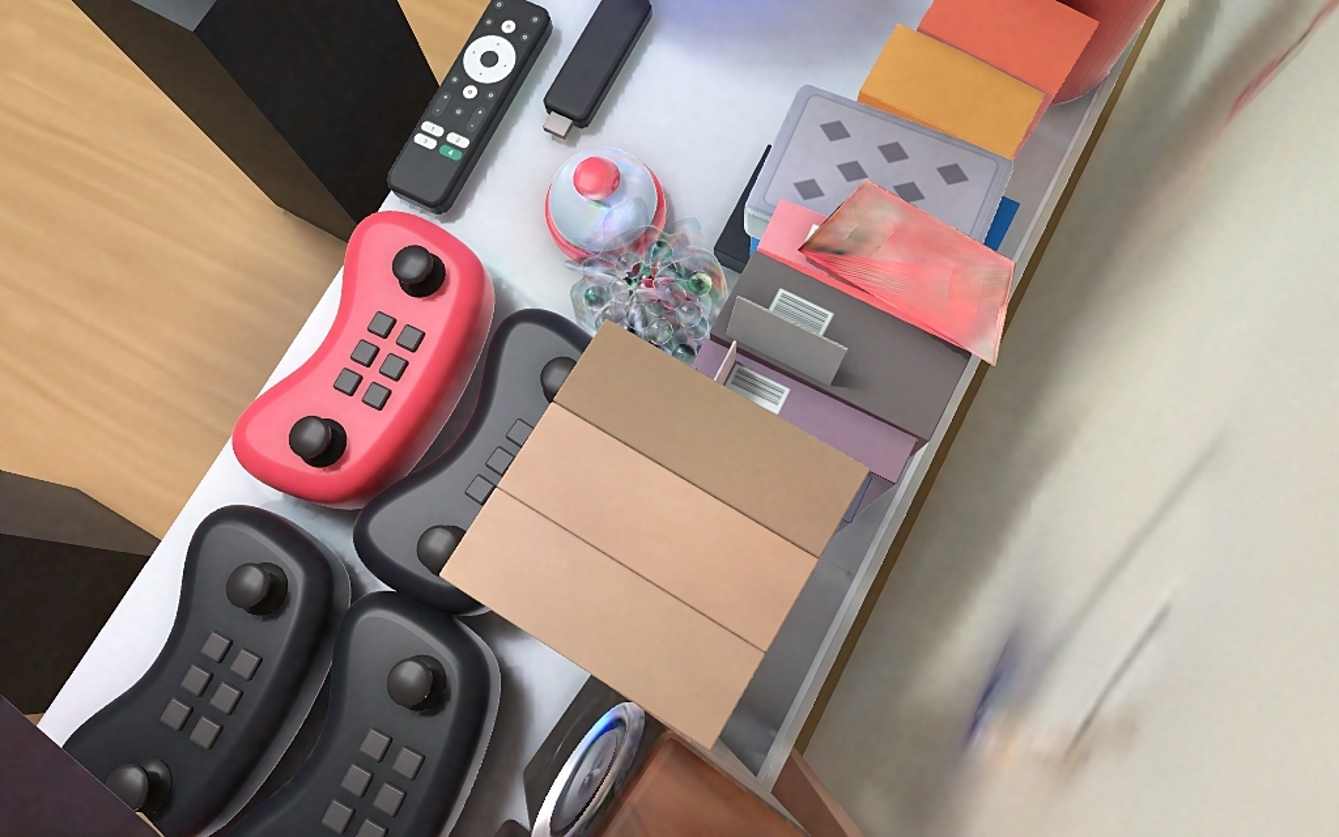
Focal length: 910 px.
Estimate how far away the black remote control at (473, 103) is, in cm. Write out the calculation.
Actual size ≈ 3.8 cm
Edges: (440, 84), (501, 120)
Apparent size = √((501 - 440)² + (120 - 84)²) = 71 px
Distance = focal length × actual size / apparent size = 910 × 3.8 / 71 = 48.7 cm
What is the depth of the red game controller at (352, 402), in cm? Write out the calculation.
Actual size ≈ 14.7 cm
Edges: (295, 496), (455, 236)
Apparent size = √((455 - 295)² + (496 - 236)²) = 305 px
Distance = focal length × actual size / apparent size = 910 × 14.7 / 305 = 43.9 cm
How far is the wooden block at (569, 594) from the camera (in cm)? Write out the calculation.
Actual size ≈ 7.5 cm
Edges: (468, 529), (737, 702)
Apparent size = √((737 - 468)² + (702 - 529)²) = 320 px
Distance = focal length × actual size / apparent size = 910 × 7.5 / 320 = 21.3 cm
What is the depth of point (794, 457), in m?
0.218
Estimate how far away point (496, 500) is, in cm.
21.9
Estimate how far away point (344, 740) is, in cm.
39.9
